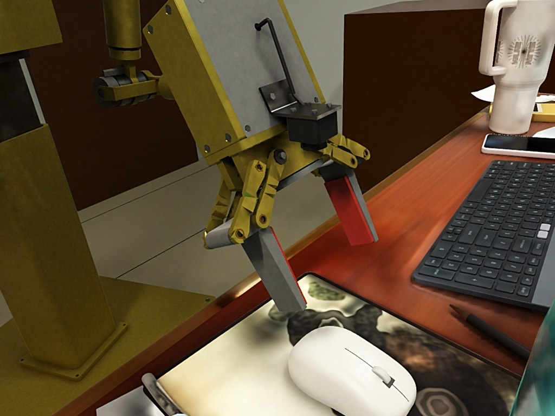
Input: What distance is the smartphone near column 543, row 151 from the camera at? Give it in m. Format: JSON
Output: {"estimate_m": 0.706}
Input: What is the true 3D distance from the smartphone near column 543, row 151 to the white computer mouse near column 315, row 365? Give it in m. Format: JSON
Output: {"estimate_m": 0.594}
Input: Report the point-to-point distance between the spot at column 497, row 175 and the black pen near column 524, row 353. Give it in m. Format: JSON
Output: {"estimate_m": 0.362}
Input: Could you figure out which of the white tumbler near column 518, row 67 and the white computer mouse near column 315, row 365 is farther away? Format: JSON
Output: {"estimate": "white tumbler"}
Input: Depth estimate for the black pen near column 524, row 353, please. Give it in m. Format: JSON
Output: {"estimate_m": 0.347}
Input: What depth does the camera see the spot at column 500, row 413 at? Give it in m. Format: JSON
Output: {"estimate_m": 0.311}
